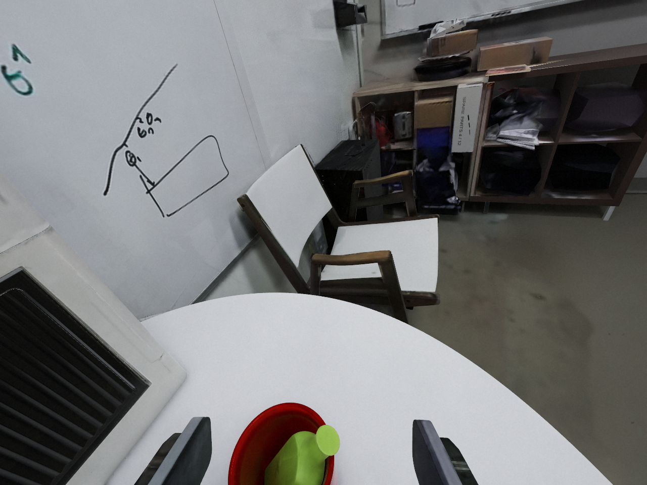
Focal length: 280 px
**Question:** What's the camera depth reading for the green toy at column 292, row 468 in cm? Roughly is fine.
**Answer:** approximately 23 centimeters

**Question:** Would you say point column 602, row 354 sits under 40 centimeters away from the camera?
**Answer:** no

**Question:** What is the distance between the camera and point column 237, row 143 in cm? Roughly is fine.
**Answer:** approximately 87 centimeters

**Question:** Please verify whether the lens is less than 20 centimeters from point column 450, row 349.
**Answer:** no

